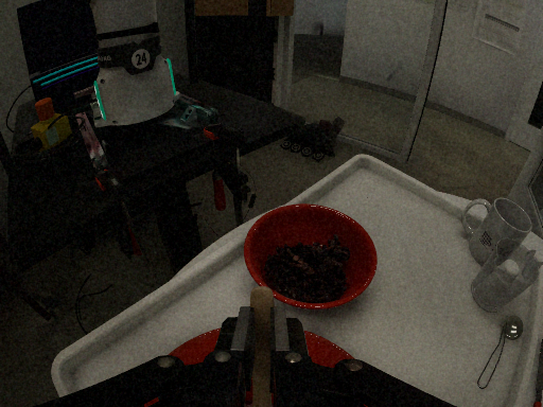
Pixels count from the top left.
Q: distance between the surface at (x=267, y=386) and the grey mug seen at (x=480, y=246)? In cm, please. 41.8 centimeters.
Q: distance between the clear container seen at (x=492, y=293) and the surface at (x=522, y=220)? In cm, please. 15.8 centimeters.
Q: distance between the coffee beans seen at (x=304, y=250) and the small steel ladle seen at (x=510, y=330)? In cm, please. 34.0 centimeters.
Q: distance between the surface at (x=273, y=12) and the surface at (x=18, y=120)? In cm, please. 150.7 centimeters.
